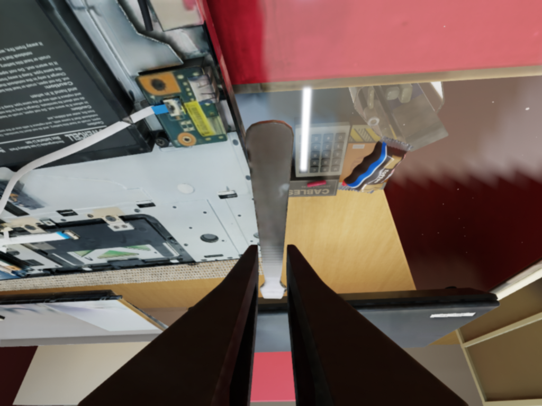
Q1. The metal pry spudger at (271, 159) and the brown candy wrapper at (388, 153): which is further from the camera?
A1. the brown candy wrapper

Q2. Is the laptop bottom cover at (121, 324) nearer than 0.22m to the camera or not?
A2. no

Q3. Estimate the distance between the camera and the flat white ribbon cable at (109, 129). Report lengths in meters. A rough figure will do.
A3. 0.12m

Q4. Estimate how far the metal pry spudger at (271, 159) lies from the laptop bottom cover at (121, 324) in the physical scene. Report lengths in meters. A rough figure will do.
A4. 0.50m

